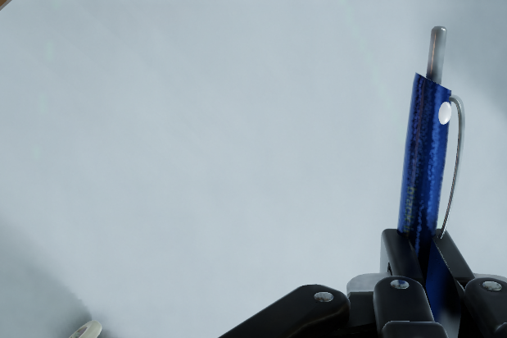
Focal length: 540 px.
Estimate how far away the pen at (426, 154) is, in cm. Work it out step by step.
True size ≈ 1.6 cm
Edge pixels: (403, 152), (461, 158)
Size in the image = sqrt((461 - 403)^2 + (158 - 152)^2) = 58 px
Depth = focal length * true size / size in the image = 540 * 1.6 / 58 = 14.9 cm
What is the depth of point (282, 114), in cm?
22.0
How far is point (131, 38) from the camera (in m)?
0.207
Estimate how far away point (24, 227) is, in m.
0.237
